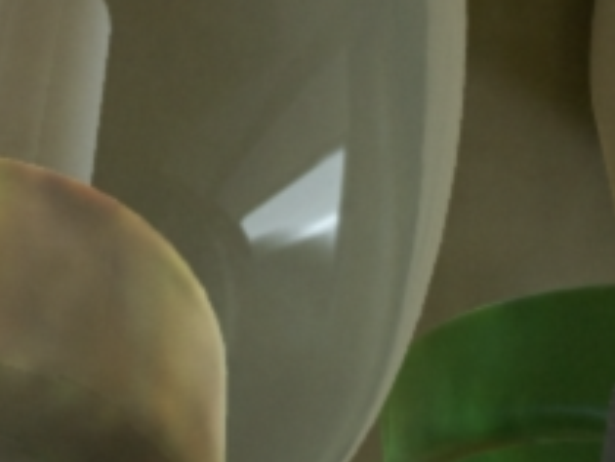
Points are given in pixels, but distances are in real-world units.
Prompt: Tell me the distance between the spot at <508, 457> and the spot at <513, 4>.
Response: 3.9 inches

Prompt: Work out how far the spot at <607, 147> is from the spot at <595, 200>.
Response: 1.9 inches

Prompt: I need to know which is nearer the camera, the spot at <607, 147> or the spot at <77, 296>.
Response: the spot at <77, 296>

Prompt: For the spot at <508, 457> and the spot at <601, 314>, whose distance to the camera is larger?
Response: the spot at <508, 457>

